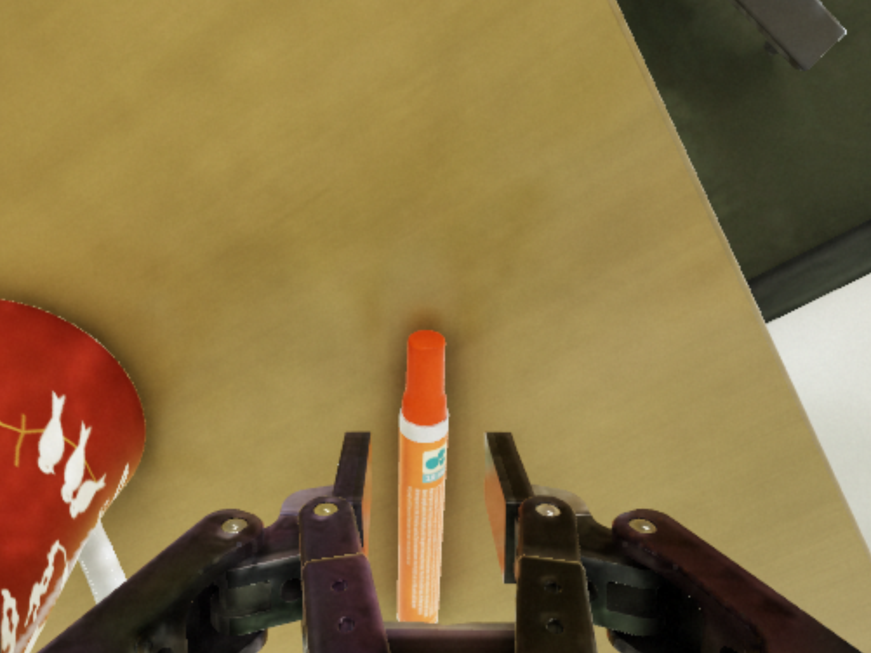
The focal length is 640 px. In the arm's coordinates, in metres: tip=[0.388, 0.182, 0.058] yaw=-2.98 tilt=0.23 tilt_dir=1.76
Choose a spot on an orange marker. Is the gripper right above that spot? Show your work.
Orange marker: pixel (416, 580)
Where the gripper would land: (425, 410)
Error right in the picture ≈ -0.002 m
Error up in the picture ≈ -0.077 m
Picture right, in the arm's axes = (cos(yaw), sin(yaw)) = (cos(-2.98), sin(-2.98)) = (-0.987, -0.161)
Picture up, in the arm's axes = (-sin(yaw), cos(yaw)) = (0.161, -0.987)
Move = error right × picture right + error up × picture up = -0.002 × (-0.987, -0.161) + (-0.077) × (0.161, -0.987) = (-0.010, 0.076) m
Goal = tip + move = (0.388, 0.182) + (-0.010, 0.076) = (0.378, 0.258) m
Distance to move = √((-0.010)² + 0.076²) = 0.077 m
Lined up (within 0.02 m)? 0.077 ≥ 0.02, so no
